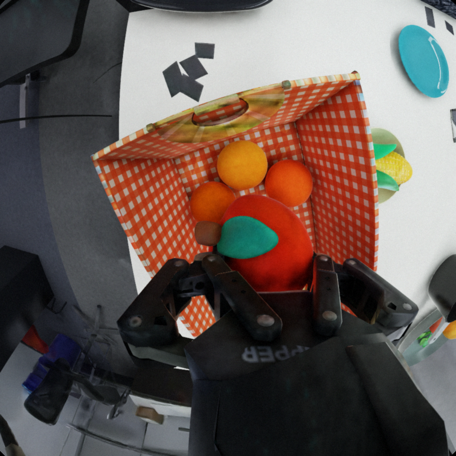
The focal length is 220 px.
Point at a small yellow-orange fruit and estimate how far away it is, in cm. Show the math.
Pixel: (245, 166)
Opposite edges: (216, 165), (267, 165)
Size in the image = 267 - 216 = 51 px
Actual size ~ 4.4 cm
Depth = focal length * actual size / size in the image = 220 * 4.4 / 51 = 19.0 cm
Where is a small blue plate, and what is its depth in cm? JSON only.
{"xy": [431, 87], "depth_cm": 14.9}
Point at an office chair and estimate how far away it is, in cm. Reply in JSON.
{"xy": [54, 379], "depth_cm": 86.4}
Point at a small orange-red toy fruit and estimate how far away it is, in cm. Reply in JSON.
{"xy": [289, 180], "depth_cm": 17.9}
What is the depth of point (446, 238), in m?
0.248
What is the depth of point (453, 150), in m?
0.185
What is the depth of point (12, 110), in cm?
79.2
